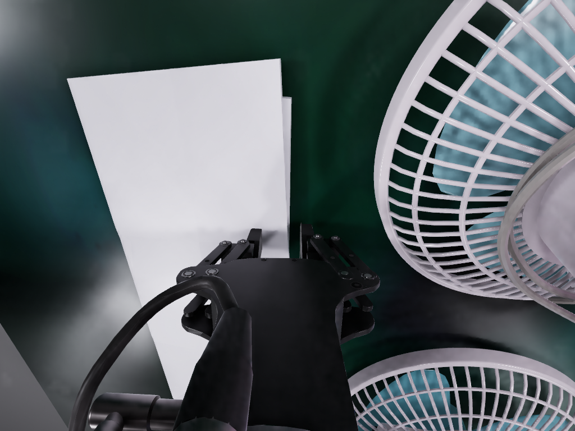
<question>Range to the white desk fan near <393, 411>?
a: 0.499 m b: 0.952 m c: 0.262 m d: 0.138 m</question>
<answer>c: 0.262 m</answer>
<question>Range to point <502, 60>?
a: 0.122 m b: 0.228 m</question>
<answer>a: 0.122 m</answer>
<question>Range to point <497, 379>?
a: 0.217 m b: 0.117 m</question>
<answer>a: 0.217 m</answer>
